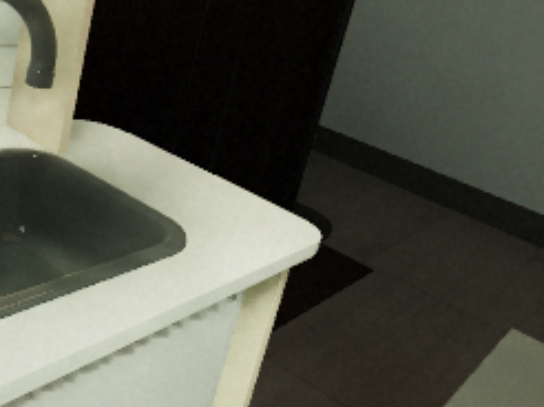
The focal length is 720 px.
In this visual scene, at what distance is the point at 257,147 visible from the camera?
1.94 m

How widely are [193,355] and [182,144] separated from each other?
1479 millimetres

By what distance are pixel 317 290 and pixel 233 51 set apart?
620 millimetres

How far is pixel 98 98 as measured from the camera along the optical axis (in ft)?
5.47

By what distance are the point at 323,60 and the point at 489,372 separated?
1.35 metres

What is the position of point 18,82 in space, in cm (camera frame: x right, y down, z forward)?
(-21.2, -10.1, 57.7)

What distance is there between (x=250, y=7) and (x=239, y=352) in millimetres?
1339

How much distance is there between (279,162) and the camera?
1988 millimetres

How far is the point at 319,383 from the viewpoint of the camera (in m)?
1.38

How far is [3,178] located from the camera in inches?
20.90

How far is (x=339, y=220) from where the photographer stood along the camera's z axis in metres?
2.17

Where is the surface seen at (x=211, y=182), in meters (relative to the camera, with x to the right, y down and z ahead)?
(-0.051, -0.018, 0.600)

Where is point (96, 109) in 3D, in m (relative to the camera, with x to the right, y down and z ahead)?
(-0.422, -0.225, 1.679)

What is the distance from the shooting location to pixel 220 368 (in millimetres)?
524

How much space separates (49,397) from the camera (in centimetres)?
35.9

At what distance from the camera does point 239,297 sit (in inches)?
19.80
